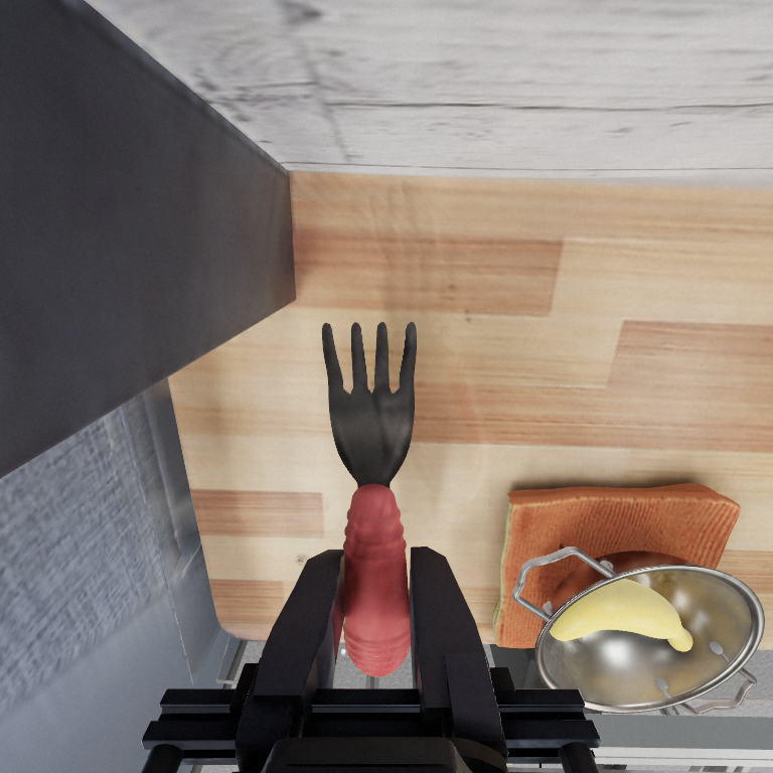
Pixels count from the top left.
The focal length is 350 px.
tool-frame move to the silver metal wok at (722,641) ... right: 16.2 cm, down: 6.8 cm, forward: 2.1 cm
